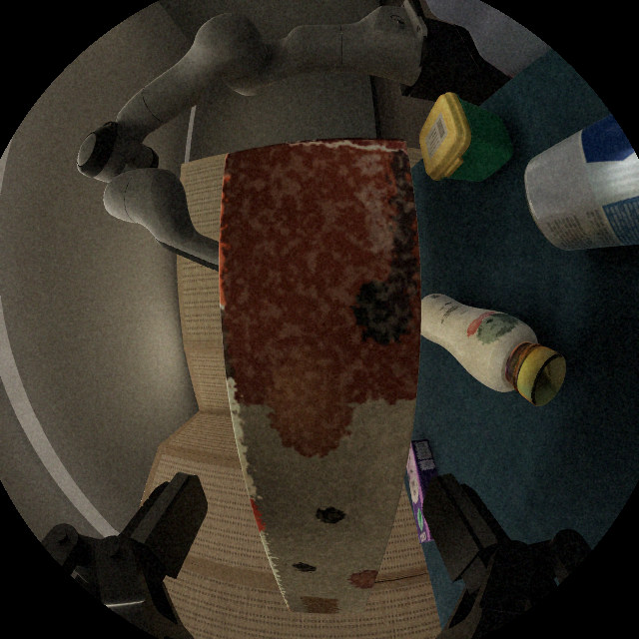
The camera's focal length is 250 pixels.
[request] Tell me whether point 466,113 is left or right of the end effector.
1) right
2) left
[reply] 1) right
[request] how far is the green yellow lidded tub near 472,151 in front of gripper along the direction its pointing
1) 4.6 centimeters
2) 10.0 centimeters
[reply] 2) 10.0 centimeters
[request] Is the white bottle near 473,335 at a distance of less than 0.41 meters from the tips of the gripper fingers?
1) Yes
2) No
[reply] 1) Yes
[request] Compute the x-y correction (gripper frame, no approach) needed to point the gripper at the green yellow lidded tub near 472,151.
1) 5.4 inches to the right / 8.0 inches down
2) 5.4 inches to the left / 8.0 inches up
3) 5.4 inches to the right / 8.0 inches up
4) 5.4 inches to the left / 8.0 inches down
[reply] 3) 5.4 inches to the right / 8.0 inches up
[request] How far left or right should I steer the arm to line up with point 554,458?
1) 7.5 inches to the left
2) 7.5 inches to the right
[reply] 2) 7.5 inches to the right
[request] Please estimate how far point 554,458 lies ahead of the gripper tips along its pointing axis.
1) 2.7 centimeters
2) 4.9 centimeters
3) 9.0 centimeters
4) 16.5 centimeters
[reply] 1) 2.7 centimeters
